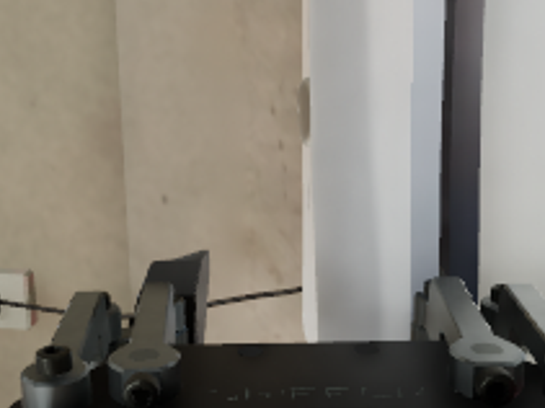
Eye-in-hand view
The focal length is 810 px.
Of the surface at (x=512, y=324) and the surface at (x=362, y=262), the more distant from the viewpoint is the surface at (x=362, y=262).
In this image, the depth of the surface at (x=112, y=138) is roughly 96.2cm.
In the real scene, the surface at (x=357, y=184) and the surface at (x=512, y=324) are separated by 4.9cm, point to point.
The distance between the camera and the surface at (x=264, y=187) comes out to 94.0cm.
Between the surface at (x=192, y=228) and the surface at (x=357, y=184), the more distant from the lens is the surface at (x=192, y=228).
